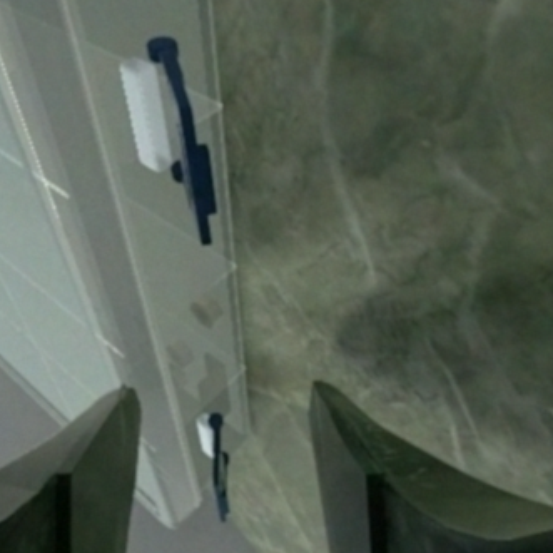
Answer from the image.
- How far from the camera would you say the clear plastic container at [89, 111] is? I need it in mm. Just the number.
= 95
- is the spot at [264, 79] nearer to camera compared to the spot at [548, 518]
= No
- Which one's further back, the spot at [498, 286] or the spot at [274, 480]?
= spot at [274, 480]
